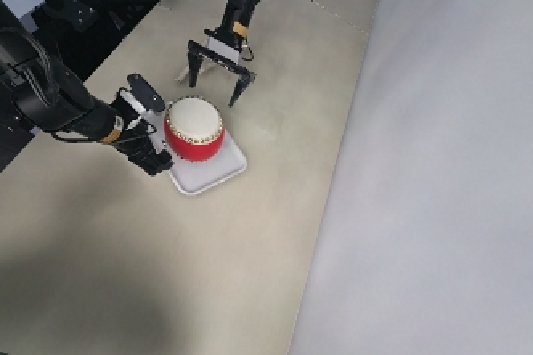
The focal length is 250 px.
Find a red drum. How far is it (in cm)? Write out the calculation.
Location: (193, 118)
Edge pixels: (193, 96), (193, 162)
Size in the image = 162 − 96 = 66 px
Real size ≈ 14.6 cm
Distance from the camera = focal length × real size / size in the image = 250 × 14.6 / 66 = 55.3 cm
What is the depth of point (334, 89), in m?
0.89
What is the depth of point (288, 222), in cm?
65.5
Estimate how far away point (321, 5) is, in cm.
102.8
